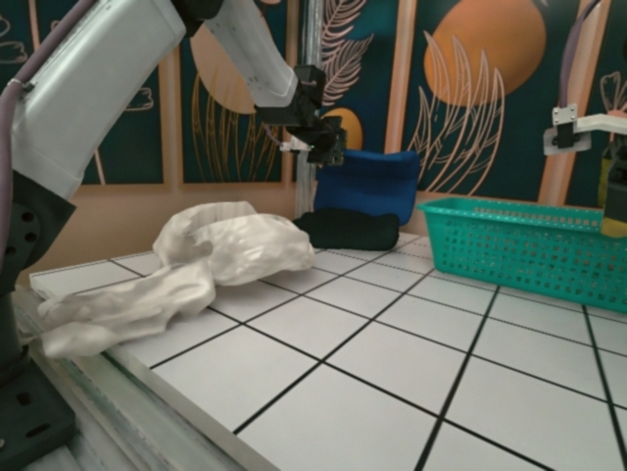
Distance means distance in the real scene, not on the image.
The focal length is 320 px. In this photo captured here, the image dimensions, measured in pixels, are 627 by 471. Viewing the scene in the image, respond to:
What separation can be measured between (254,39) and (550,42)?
58.2 centimetres

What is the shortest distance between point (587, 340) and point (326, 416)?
1.005 feet

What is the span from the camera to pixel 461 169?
2.424ft

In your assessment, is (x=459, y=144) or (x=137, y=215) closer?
(x=137, y=215)

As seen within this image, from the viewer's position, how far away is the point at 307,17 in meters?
0.888

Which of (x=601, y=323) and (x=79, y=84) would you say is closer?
(x=79, y=84)

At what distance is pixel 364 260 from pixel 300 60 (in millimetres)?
635

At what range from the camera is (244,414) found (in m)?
0.215

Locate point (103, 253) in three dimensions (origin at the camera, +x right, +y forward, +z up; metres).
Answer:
(-0.376, 0.574, -0.032)

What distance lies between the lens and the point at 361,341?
0.311 m

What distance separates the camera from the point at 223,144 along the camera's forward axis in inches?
29.16

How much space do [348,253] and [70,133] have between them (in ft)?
1.530

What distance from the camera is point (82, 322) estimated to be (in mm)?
269

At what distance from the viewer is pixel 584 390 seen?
0.259 m

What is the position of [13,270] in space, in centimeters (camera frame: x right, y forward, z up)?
(-18.8, 20.1, -2.2)

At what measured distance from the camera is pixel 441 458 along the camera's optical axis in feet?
0.626

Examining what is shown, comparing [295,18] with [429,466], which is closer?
[429,466]
